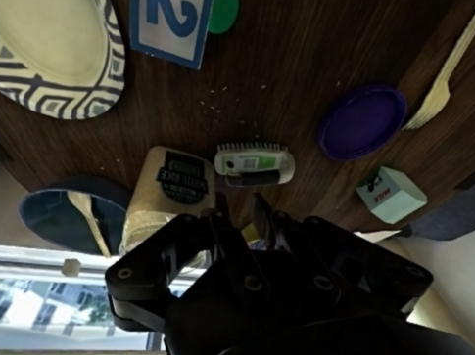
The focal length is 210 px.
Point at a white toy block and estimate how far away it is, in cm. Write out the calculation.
Pixel: (156, 13)
Edge pixels: (130, 21), (209, 21)
Span in pixels = 209 - 130 = 79 px
Real span ≈ 3.0 cm
Depth = focal length × real span / span in pixels = 210 × 3.0 / 79 = 8.0 cm
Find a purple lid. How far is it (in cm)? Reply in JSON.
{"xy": [357, 123], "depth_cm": 26.6}
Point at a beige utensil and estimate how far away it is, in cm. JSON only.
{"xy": [425, 114], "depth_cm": 24.8}
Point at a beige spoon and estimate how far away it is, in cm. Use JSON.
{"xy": [82, 206], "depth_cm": 33.9}
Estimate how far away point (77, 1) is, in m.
0.180
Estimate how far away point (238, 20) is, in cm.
19.2
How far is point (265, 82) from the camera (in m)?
0.232
